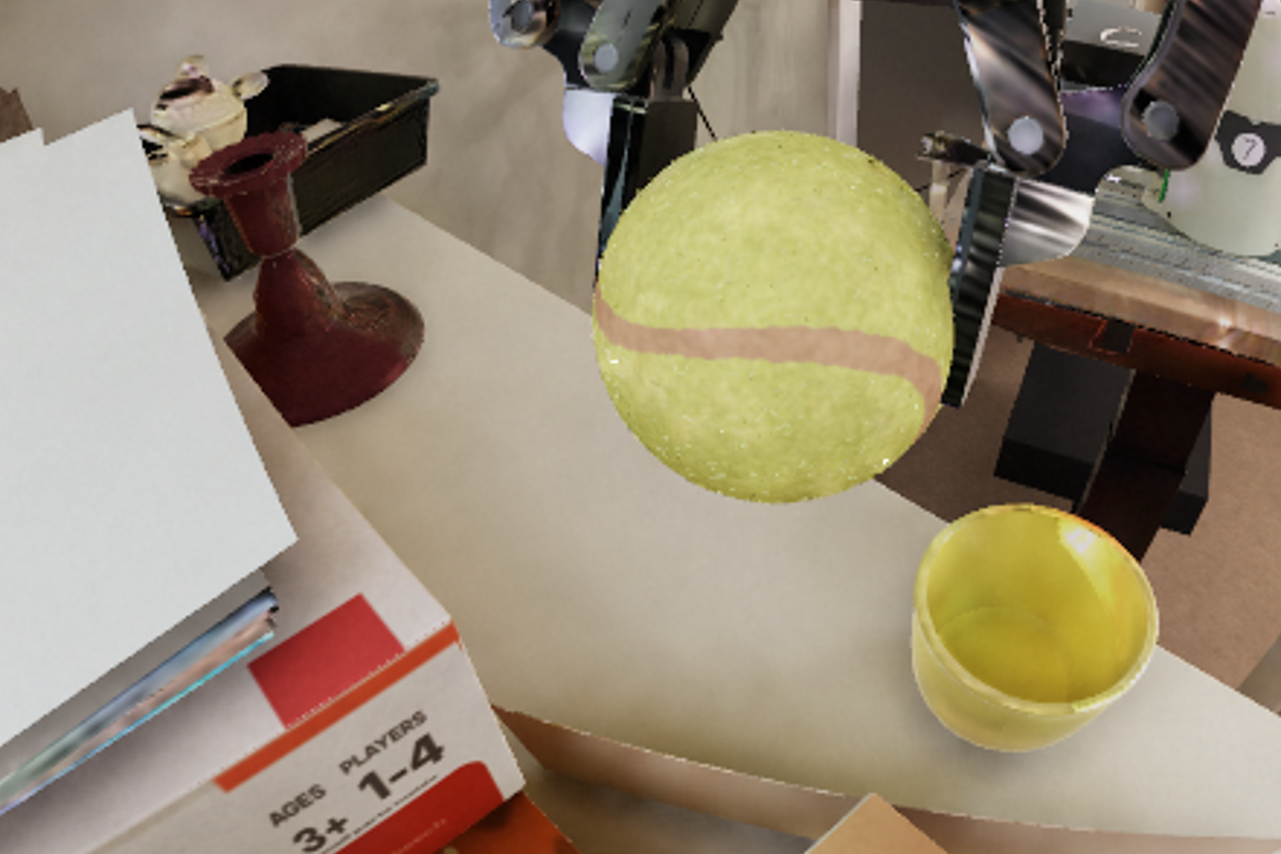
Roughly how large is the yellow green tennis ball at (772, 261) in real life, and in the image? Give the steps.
Physical span ~ 5.7 cm
Edges: (772, 131), (772, 504)
Span in pixels = 504 - 131 = 373 px
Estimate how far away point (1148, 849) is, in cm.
11.3
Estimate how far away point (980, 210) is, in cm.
11.4
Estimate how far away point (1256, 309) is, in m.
0.680
